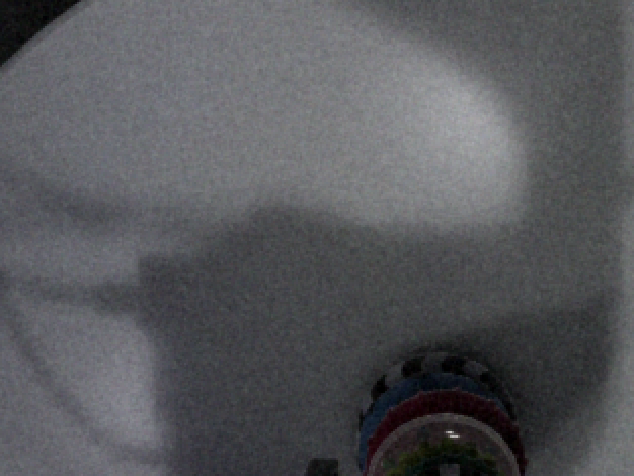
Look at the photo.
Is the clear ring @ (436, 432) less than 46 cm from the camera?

yes

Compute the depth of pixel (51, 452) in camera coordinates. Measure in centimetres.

47.7 cm

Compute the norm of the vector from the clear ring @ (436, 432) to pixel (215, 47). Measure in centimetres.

27.3 cm

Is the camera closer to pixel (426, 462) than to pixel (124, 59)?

yes

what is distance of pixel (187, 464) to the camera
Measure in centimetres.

46.4 cm

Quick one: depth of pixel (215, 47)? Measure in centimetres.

43.5 cm

